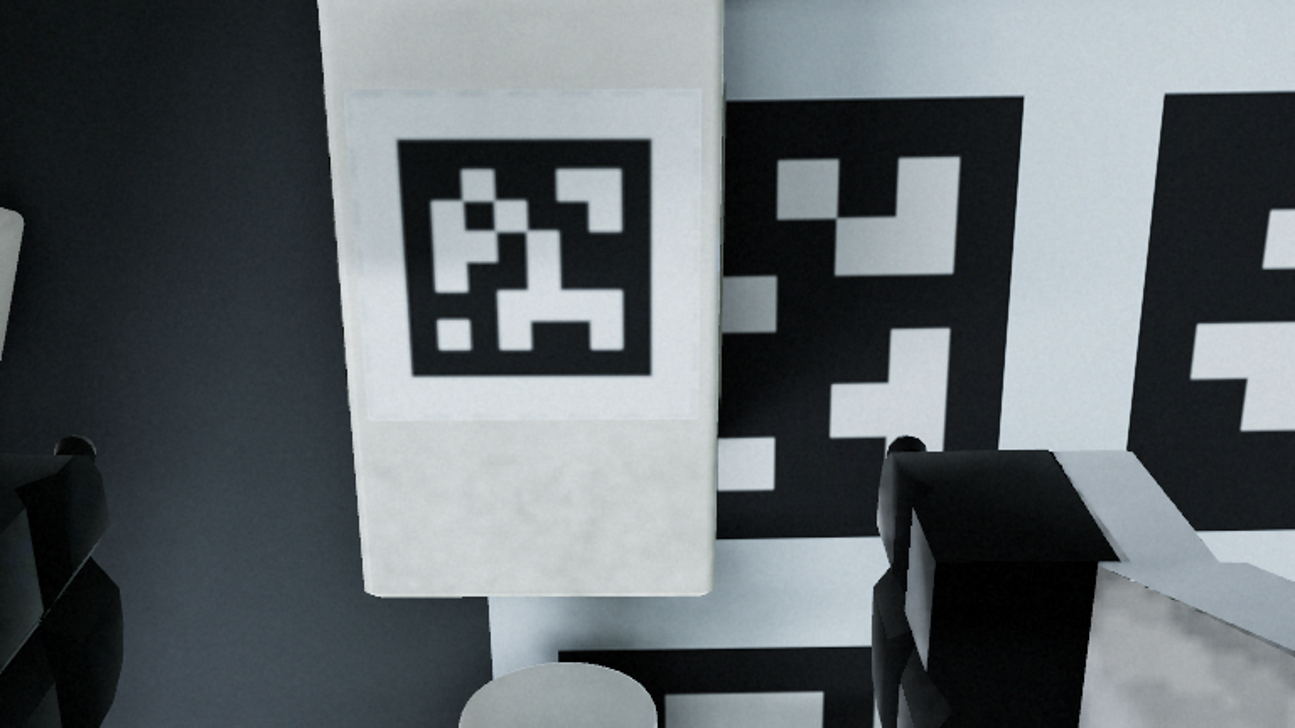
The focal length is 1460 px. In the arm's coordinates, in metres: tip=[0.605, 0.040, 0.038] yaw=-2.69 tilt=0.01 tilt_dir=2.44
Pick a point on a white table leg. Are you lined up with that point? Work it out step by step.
White table leg: at (499, 214)
Going straight down, the gripper lands at: (525, 401)
Gap right in the picture ≈ -0.002 m
Gap up in the picture ≈ 0.015 m
Picture right, in the arm's axes = (cos(yaw), sin(yaw)) = (cos(-2.69), sin(-2.69)) = (-0.900, -0.436)
Picture up, in the arm's axes = (-sin(yaw), cos(yaw)) = (0.436, -0.900)
Move = gap right · picture right + gap up · picture up = -0.002 · (-0.900, -0.436) + 0.015 · (0.436, -0.900) = (0.008, -0.013) m
Goal = tip + move = (0.605, 0.040) + (0.008, -0.013) = (0.613, 0.027) m
Length of the move = √(0.008² + (-0.013)²) = 0.015 m
Lined up (within 0.02 m)? 0.015 < 0.02, so yes
